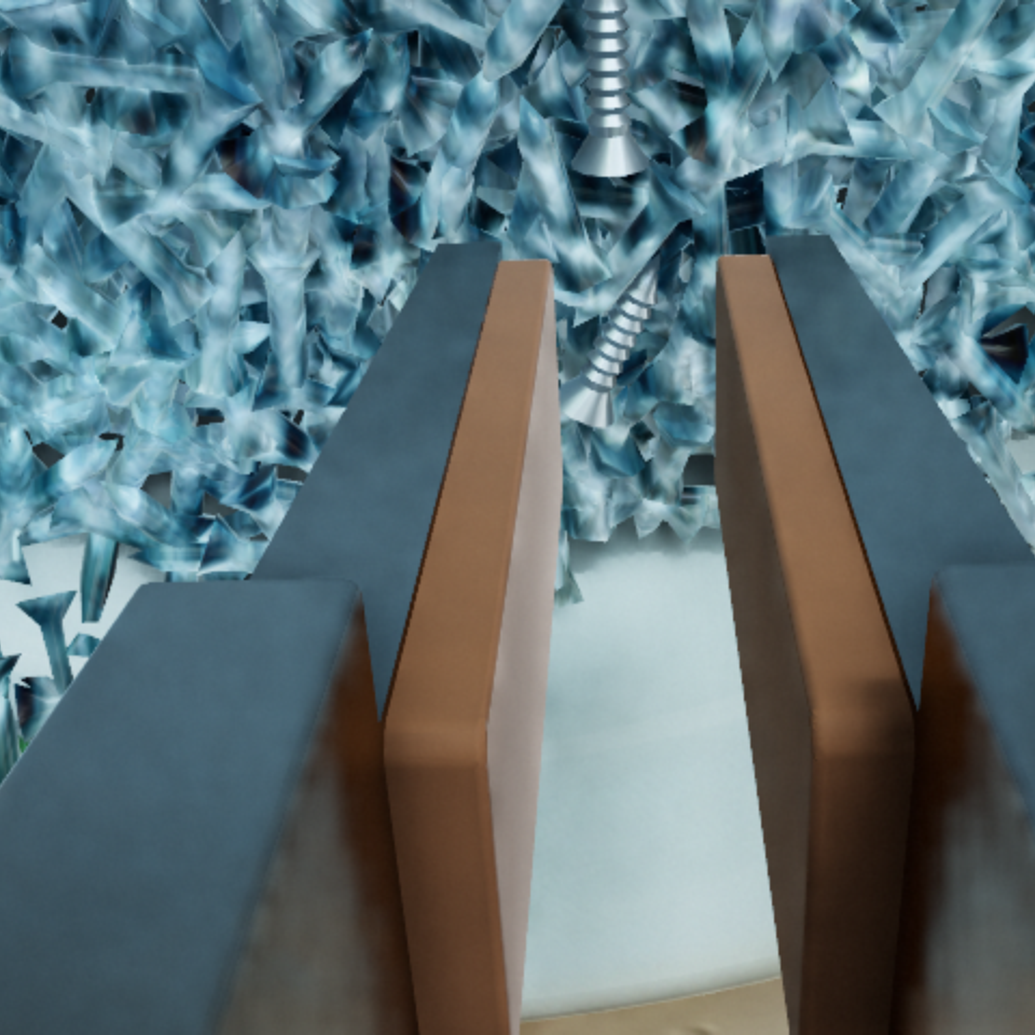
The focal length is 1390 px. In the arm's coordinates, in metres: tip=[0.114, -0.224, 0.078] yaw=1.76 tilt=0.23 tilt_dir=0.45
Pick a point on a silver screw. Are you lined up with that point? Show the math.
Silver screw: pixel (609, 121)
Going straight down, the gripper lands at: (615, 206)
Offset right in the image ≈ -0.001 m
Offset up in the image ≈ 0.007 m
Image right, in the arm's axes = (cos(yaw), sin(yaw)) = (cos(1.76), sin(1.76)) = (-0.188, 0.982)
Image up, in the arm's axes = (-sin(yaw), cos(yaw)) = (-0.982, -0.188)
Move = offset right · image right + offset up · image up = -0.001 · (-0.188, 0.982) + 0.007 · (-0.982, -0.188) = (-0.007, -0.002) m
New position = tip + move = (0.114, -0.224) + (-0.007, -0.002) = (0.107, -0.226) m
Length of the move = √((-0.007)² + (-0.002)²) = 0.007 m
Lined up (within 0.02 m)? 0.007 < 0.02, so yes
